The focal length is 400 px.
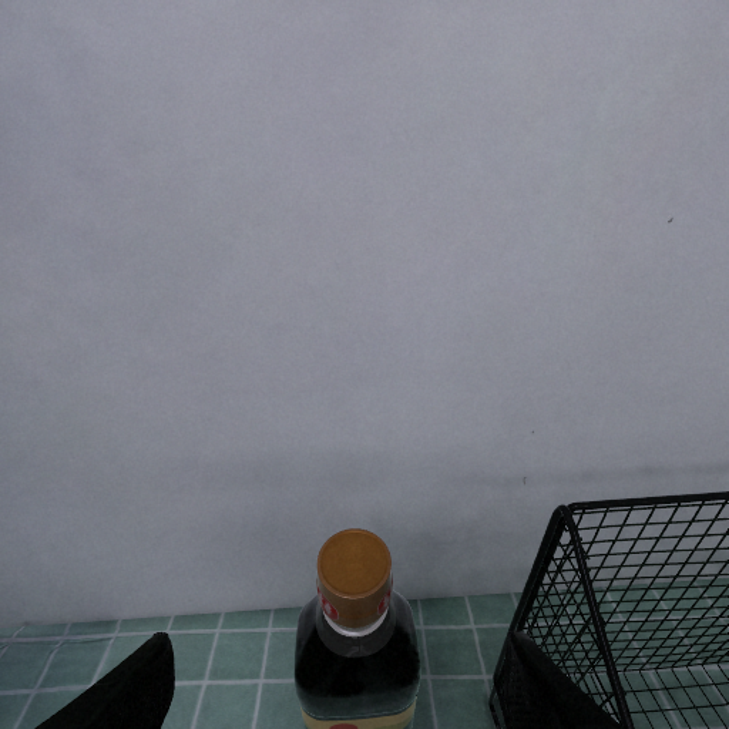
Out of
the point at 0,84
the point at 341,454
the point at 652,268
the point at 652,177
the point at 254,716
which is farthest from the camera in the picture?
the point at 254,716

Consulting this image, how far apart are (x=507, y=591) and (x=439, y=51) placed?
43.9cm

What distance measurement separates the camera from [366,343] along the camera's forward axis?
9.44 inches

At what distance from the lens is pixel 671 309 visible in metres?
0.241

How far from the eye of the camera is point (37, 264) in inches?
8.00

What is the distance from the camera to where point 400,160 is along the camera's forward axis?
189 mm

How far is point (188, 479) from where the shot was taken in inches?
11.35

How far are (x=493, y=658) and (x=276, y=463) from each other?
0.264m

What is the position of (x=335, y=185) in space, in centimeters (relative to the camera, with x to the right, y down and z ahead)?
(-1.4, -8.7, 19.3)

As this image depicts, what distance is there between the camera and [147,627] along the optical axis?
371 mm

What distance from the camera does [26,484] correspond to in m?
0.281

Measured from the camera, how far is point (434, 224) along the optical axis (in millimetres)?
206

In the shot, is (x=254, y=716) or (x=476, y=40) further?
(x=254, y=716)

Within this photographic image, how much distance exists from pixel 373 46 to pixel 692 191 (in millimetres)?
176

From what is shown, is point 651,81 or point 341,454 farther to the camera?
point 341,454

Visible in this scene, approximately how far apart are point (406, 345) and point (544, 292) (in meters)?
0.085

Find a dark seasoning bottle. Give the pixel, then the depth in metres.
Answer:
[355,631], 0.173 metres

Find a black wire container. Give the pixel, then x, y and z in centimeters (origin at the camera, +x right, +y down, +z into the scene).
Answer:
[536, 575], at (9.8, 12.0, 22.6)

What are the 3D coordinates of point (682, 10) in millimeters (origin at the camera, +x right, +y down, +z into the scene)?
(134, -149, 167)
